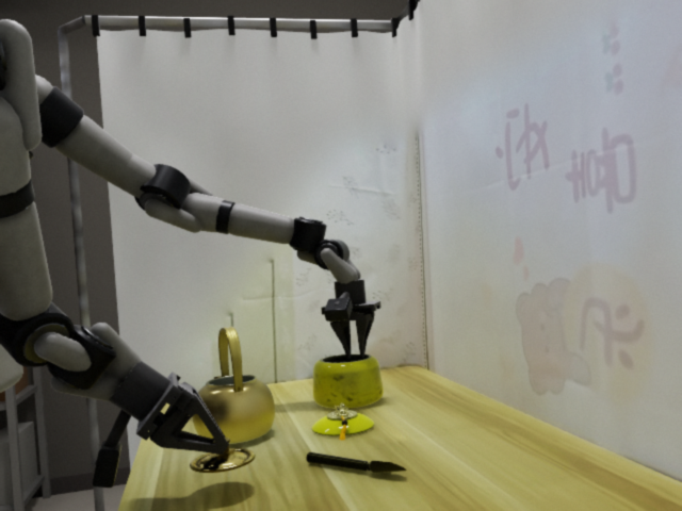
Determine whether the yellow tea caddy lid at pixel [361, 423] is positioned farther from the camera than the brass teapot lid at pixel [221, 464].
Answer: yes
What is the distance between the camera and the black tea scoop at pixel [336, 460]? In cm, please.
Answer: 77.4
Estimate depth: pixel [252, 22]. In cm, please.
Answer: 137.3
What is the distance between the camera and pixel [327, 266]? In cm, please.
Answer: 111.2
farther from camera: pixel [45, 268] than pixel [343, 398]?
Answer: no
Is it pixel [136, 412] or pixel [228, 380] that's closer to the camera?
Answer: pixel [136, 412]
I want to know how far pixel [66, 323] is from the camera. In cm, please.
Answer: 62.7
